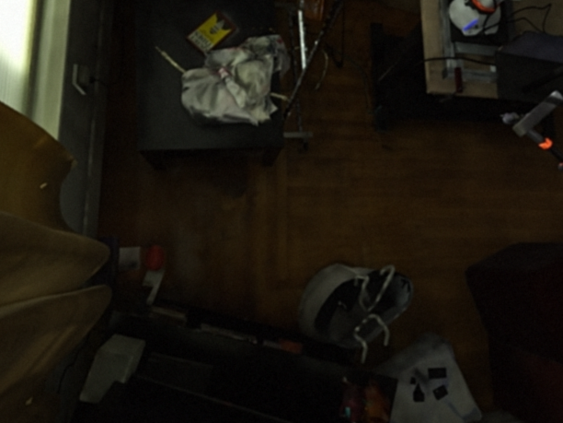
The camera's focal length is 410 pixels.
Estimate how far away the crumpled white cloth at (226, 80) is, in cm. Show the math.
True size ≈ 33.9 cm
Edges: (182, 80), (270, 80)
Size in the image = 270 - 182 = 88 px
Distance = focal length · true size / size in the image = 410 · 33.9 / 88 = 157.9 cm
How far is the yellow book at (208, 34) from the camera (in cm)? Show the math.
True size ≈ 18.6 cm
Edges: (194, 47), (227, 18)
Size in the image = √((227 - 194)² + (47 - 18)²) = 44 px
Distance = focal length · true size / size in the image = 410 · 18.6 / 44 = 173.3 cm
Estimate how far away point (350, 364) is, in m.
1.859
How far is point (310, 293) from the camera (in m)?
2.023
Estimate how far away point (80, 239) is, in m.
0.932
